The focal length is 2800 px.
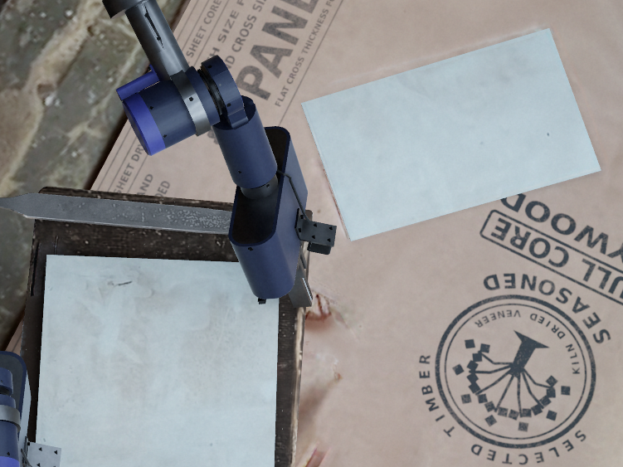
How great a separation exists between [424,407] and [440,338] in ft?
0.30

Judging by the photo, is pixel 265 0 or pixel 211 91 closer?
pixel 211 91

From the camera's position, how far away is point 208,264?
2.92 meters

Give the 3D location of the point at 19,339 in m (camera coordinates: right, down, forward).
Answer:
(-0.354, 0.129, 3.392)

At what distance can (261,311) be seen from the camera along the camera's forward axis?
2904 mm

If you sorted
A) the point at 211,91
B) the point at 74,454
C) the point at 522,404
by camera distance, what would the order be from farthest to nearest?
1. the point at 522,404
2. the point at 74,454
3. the point at 211,91

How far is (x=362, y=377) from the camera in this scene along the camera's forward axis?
11.153 ft

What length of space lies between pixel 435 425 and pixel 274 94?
0.47 meters

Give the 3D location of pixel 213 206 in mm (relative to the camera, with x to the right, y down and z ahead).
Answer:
(-103, -29, 2960)

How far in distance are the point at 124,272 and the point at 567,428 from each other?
72.2 centimetres

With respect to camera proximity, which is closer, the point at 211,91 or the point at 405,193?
the point at 211,91

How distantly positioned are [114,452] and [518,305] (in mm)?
765

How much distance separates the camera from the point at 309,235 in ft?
9.23

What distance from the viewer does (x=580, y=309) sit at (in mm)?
3446

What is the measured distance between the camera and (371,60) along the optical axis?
3.55 metres

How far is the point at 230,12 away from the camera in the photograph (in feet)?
11.68

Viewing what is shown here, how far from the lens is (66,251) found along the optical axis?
115.49 inches
